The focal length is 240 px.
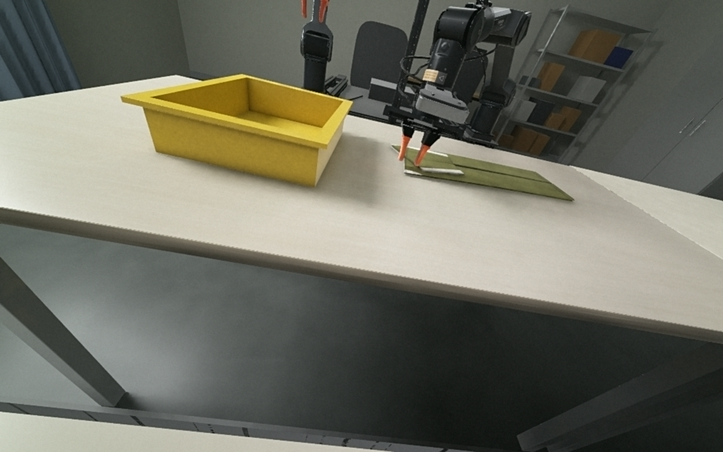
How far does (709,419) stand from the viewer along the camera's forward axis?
3.410ft

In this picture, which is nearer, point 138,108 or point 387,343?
point 138,108

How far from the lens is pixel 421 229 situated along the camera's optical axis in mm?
370

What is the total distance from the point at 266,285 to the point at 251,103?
0.775 meters

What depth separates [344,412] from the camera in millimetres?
794

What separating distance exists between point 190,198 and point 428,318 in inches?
43.20

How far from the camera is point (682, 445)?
0.931m

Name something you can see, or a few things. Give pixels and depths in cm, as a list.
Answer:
- tub (225,138): 36.4 cm

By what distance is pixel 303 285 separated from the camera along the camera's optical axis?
1153mm

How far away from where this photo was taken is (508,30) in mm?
522

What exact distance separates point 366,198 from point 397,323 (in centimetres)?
85.4

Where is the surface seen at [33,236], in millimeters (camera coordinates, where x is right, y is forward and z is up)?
(-1424, 1062, -48)

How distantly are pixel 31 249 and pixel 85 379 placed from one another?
2.850 feet

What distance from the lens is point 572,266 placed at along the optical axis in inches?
14.73

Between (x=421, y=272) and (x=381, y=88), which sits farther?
(x=381, y=88)

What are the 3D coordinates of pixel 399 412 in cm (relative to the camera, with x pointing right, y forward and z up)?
(13.0, 82.8, -62.9)

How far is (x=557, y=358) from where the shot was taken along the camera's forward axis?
1124mm

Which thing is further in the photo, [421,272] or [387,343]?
[387,343]
